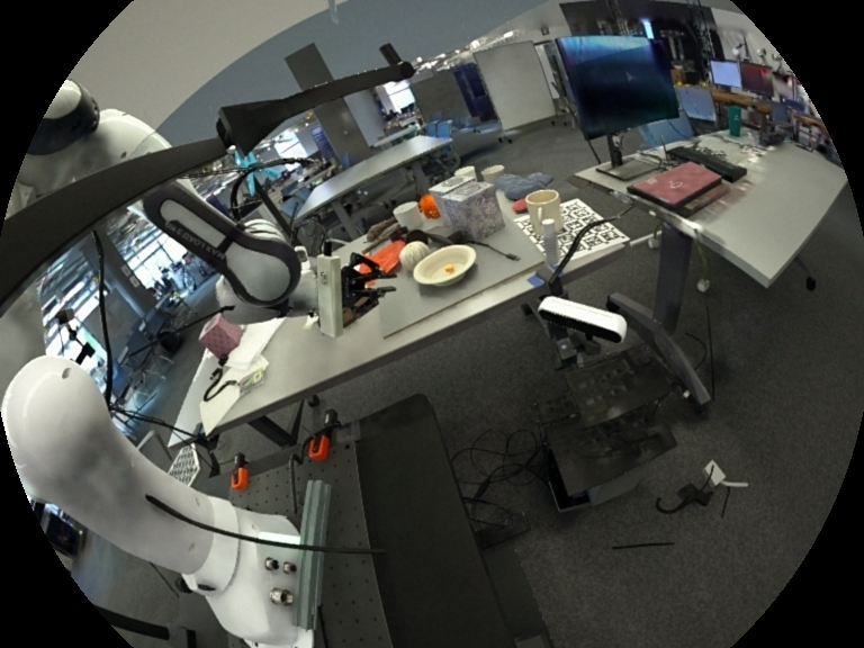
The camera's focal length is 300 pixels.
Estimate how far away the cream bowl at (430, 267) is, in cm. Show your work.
True size ≈ 15.5 cm
Edges: (417, 281), (475, 252)
Apparent size = √((475 − 417)² + (281 − 252)²) = 65 px
Distance from the camera = focal length × true size / apparent size = 300 × 15.5 / 65 = 71.5 cm
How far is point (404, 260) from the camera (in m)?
0.78
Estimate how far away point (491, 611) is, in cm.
20.4
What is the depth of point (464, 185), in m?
0.82
